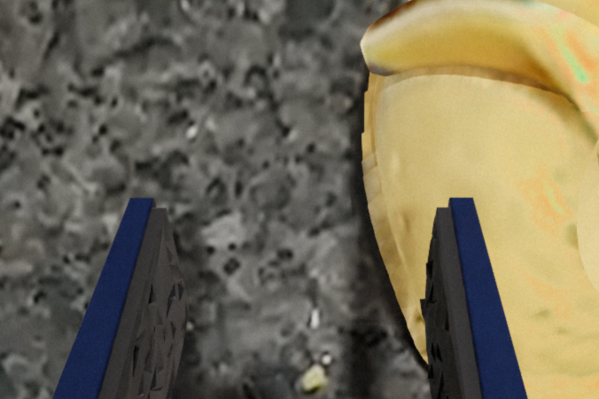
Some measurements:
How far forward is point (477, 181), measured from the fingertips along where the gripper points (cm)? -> 2.4cm.
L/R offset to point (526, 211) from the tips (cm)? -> Right by 4.1cm.
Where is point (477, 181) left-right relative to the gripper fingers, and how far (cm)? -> Right by 3.3cm.
